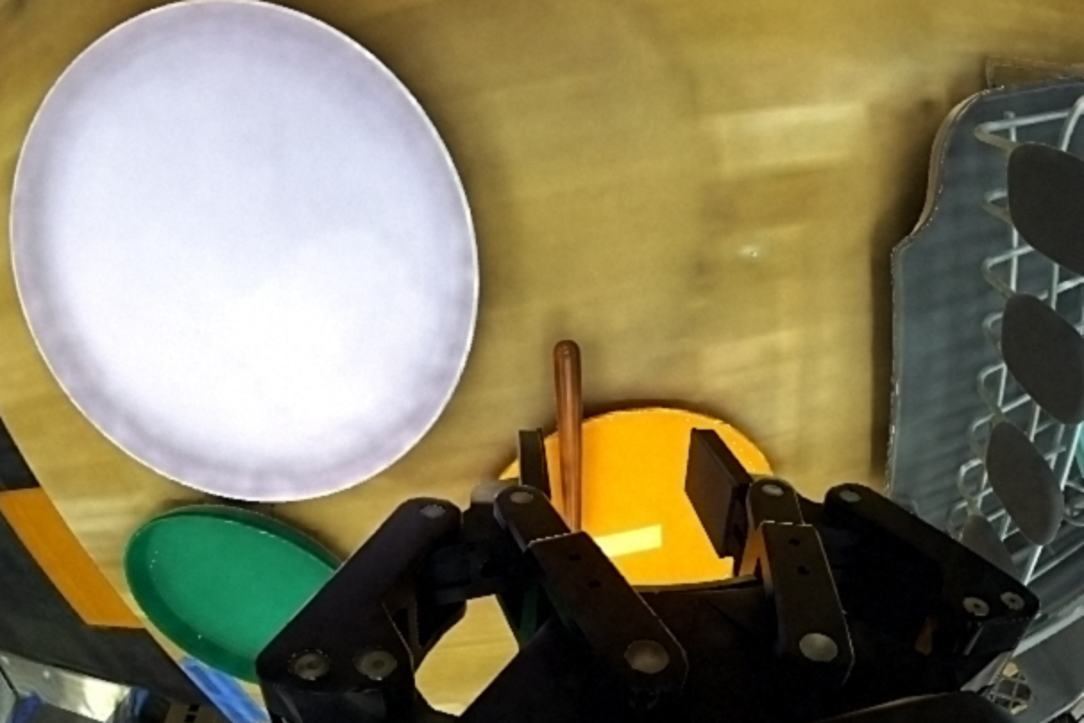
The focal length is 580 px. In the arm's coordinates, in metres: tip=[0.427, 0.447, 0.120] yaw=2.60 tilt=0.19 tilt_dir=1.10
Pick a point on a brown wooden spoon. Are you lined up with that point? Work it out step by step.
Brown wooden spoon: at (566, 407)
Going straight down, the gripper lands at: (573, 318)
Offset right in the image ≈ -0.004 m
Offset up in the image ≈ -0.035 m
Image right, in the arm's axes = (cos(yaw), sin(yaw)) = (cos(2.60), sin(2.60)) = (-0.857, 0.516)
Image up, in the arm's axes = (-sin(yaw), cos(yaw)) = (-0.516, -0.857)
Move = offset right × image right + offset up × image up = -0.004 × (-0.857, 0.516) + (-0.035) × (-0.516, -0.857) = (0.021, 0.028) m
New position = tip + move = (0.427, 0.447) + (0.021, 0.028) = (0.448, 0.475) m
Length of the move = √(0.021² + 0.028²) = 0.035 m
Lined up (within 0.02 m)? 0.035 ≥ 0.02, so no
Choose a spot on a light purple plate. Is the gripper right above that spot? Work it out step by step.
Light purple plate: at (174, 244)
Going straight down, the gripper lands at: (573, 318)
Offset right in the image ≈ -0.187 m
Offset up in the image ≈ 0.041 m
Image right, in the arm's axes = (cos(yaw), sin(yaw)) = (cos(2.60), sin(2.60)) = (-0.857, 0.516)
Image up, in the arm's axes = (-sin(yaw), cos(yaw)) = (-0.516, -0.857)
Move = offset right × image right + offset up × image up = -0.187 × (-0.857, 0.516) + 0.041 × (-0.516, -0.857) = (0.139, -0.132) m
New position = tip + move = (0.427, 0.447) + (0.139, -0.132) = (0.566, 0.315) m
Length of the move = √(0.139² + (-0.132)²) = 0.192 m
Lined up (within 0.02 m)? 0.192 ≥ 0.02, so no
